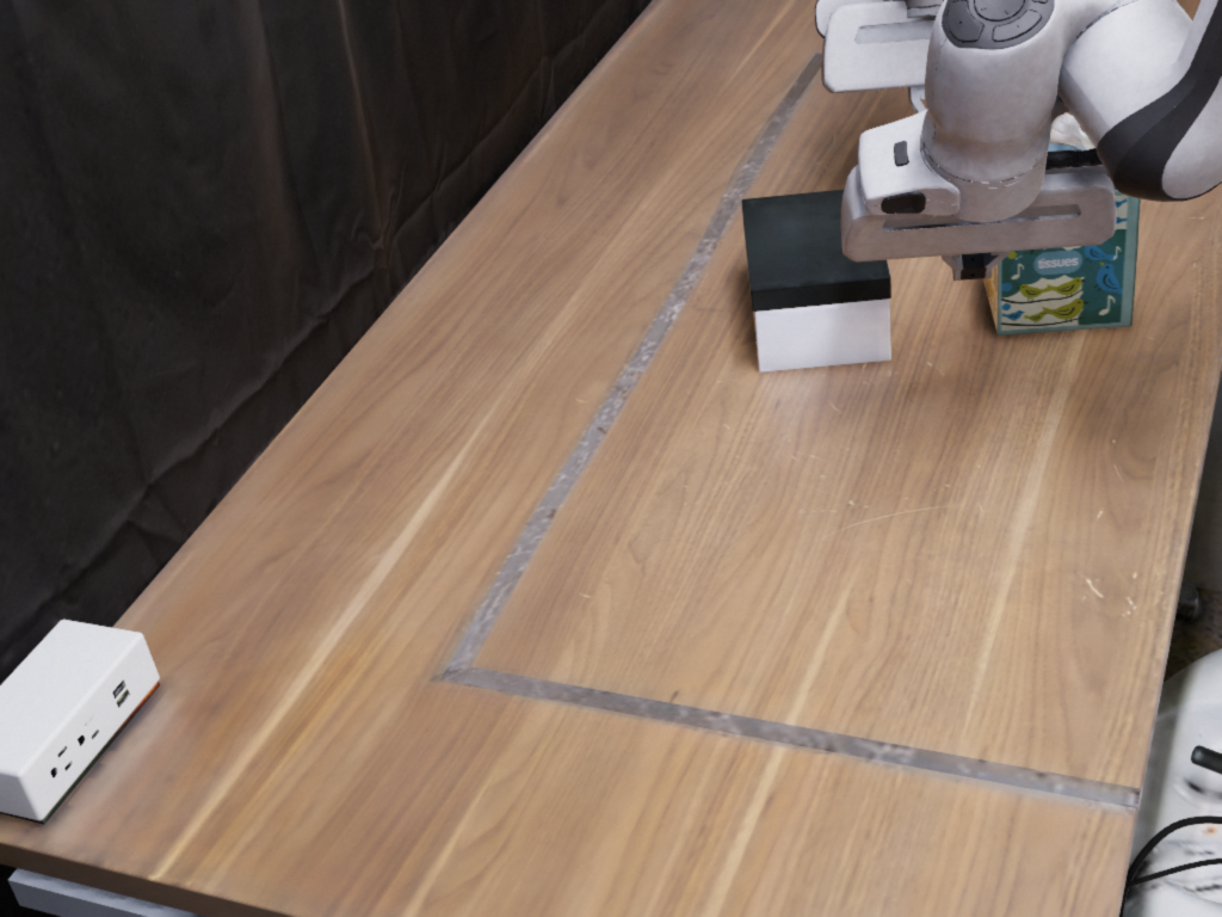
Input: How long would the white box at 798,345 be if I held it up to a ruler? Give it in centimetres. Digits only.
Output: 11
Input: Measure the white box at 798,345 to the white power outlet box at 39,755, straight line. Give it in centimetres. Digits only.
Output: 68
